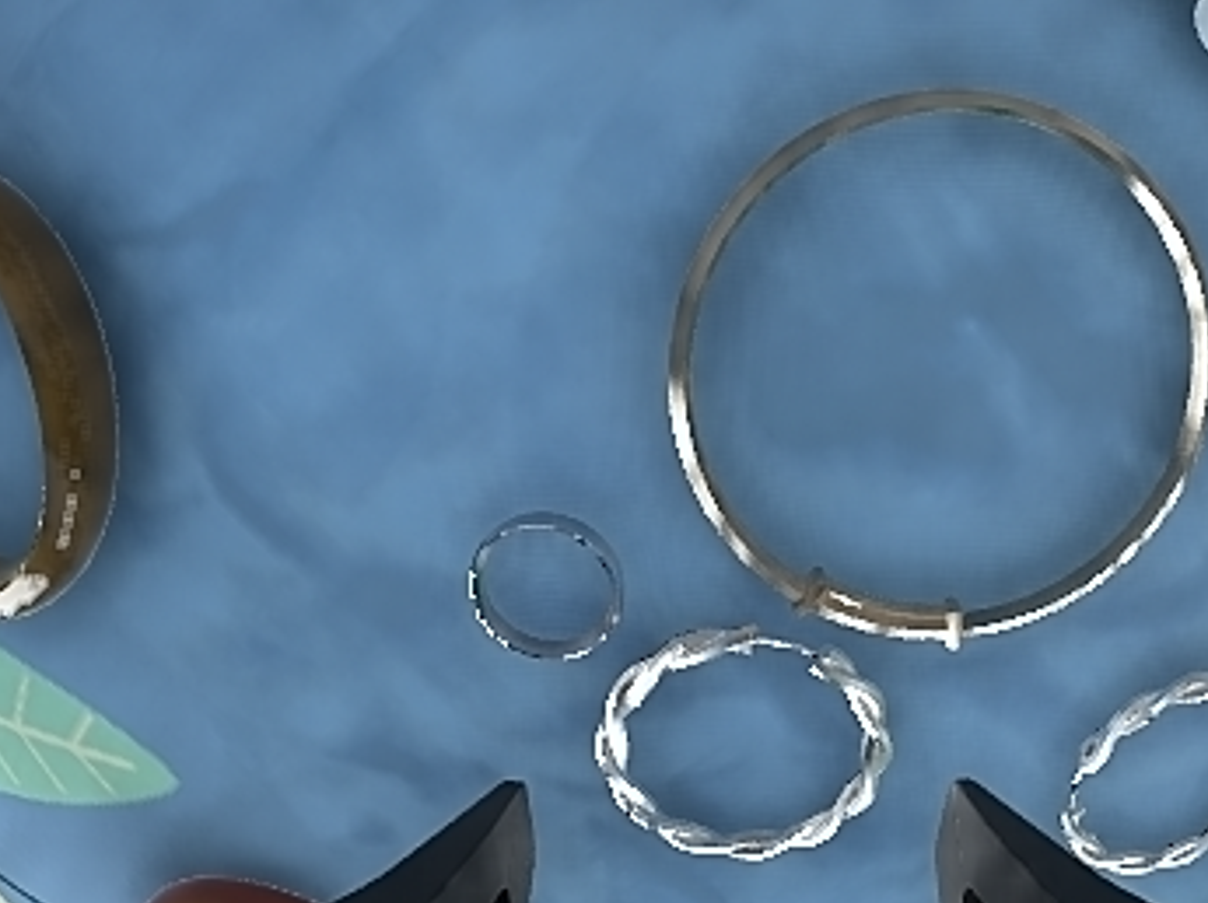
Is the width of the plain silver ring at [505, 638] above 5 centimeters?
nope
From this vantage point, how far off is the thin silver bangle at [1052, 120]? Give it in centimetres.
approx. 8.5 centimeters
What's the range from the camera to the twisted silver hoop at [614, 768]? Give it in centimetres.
approx. 11.9 centimeters
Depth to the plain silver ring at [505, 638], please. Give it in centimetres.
approx. 11.2 centimeters
